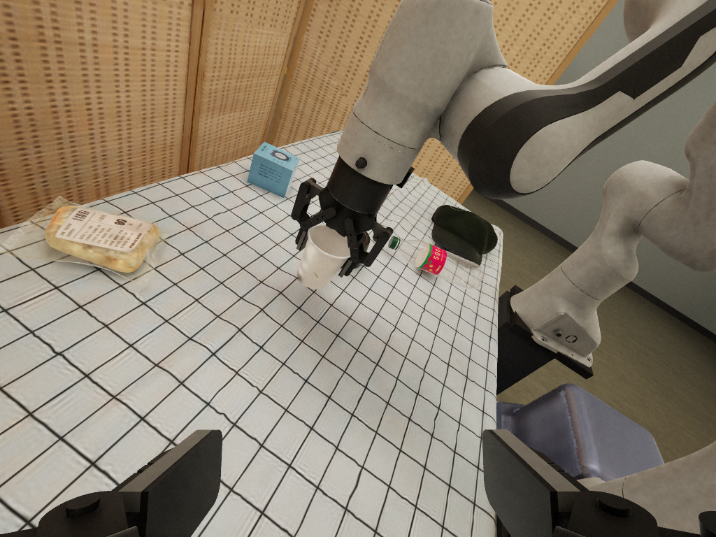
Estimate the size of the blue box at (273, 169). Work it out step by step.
Physical size ≈ 9.8 cm
Edges: (251, 160), (293, 178)
Apparent size = √((293 - 251)² + (178 - 160)²) = 46 px
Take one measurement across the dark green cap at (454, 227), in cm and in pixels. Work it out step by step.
Physical size ≈ 20.1 cm
Edges: (432, 215), (492, 249)
Apparent size = √((492 - 432)² + (249 - 215)²) = 69 px
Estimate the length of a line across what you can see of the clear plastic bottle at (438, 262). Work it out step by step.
Physical size ≈ 21.0 cm
Edges: (396, 244), (480, 280)
Apparent size = √((480 - 396)² + (280 - 244)²) = 91 px
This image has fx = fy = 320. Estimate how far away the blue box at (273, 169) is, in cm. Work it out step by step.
Distance = focal length × physical size / apparent size = 320 × 9.8 / 46 = 68.2 cm
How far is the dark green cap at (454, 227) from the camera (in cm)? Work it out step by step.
Distance = focal length × physical size / apparent size = 320 × 20.1 / 69 = 93.2 cm
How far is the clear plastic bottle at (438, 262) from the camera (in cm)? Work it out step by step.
Distance = focal length × physical size / apparent size = 320 × 21.0 / 91 = 73.8 cm
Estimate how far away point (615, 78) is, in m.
0.255
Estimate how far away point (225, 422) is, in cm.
35.1
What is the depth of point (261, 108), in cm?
123.8
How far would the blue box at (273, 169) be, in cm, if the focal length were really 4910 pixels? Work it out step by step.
Distance = focal length × physical size / apparent size = 4910 × 9.8 / 46 = 1046.0 cm
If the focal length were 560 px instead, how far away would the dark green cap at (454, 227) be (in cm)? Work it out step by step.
Distance = focal length × physical size / apparent size = 560 × 20.1 / 69 = 163.1 cm
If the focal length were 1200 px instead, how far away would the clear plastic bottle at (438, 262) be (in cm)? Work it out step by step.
Distance = focal length × physical size / apparent size = 1200 × 21.0 / 91 = 276.9 cm
